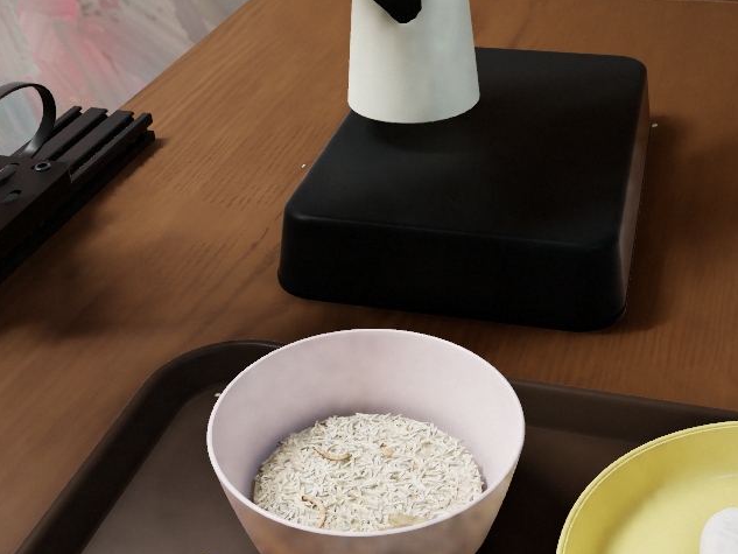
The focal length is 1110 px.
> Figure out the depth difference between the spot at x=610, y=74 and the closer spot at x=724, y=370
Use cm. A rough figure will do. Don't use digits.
Nineteen centimetres
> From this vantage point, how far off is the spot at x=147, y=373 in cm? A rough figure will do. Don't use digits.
Fifty-three centimetres
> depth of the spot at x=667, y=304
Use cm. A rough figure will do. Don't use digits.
Fifty-seven centimetres
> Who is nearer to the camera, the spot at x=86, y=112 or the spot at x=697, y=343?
The spot at x=697, y=343
